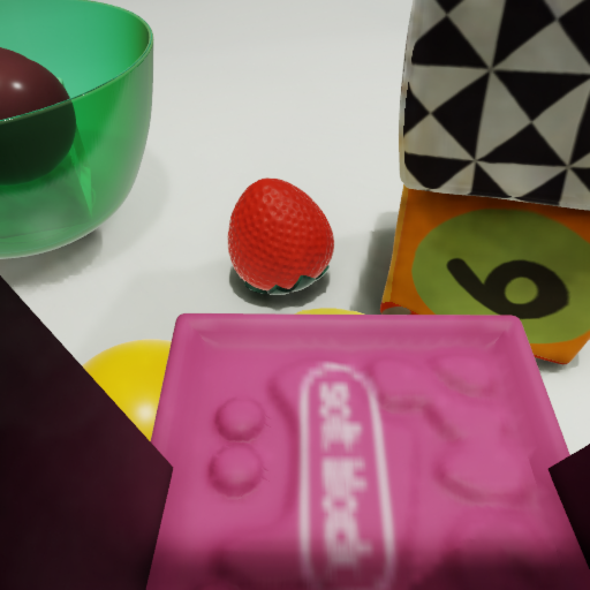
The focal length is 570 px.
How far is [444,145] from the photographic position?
160 millimetres

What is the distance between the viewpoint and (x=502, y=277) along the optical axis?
0.656 ft

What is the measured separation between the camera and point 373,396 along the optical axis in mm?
79

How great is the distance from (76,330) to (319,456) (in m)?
0.191

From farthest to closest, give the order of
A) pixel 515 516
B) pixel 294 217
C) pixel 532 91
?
pixel 294 217 → pixel 532 91 → pixel 515 516

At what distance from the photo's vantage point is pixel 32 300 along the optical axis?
0.252 m

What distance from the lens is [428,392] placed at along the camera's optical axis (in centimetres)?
7.9

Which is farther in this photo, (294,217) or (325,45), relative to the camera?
(325,45)

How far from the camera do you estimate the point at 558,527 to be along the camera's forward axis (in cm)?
6.6

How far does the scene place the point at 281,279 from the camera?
0.764 feet

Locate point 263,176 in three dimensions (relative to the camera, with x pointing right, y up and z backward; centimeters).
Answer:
(-1.8, 6.7, -32.4)

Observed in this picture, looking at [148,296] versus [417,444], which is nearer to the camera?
[417,444]

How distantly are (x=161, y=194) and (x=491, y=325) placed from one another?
0.255m

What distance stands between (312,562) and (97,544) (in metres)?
0.026

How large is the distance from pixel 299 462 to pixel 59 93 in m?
0.193

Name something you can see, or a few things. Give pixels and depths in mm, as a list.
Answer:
- red toy strawberry (280,251): 226 mm

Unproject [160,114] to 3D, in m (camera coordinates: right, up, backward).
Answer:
(-0.090, 0.121, -0.382)

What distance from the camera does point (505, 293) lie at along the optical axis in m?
0.204
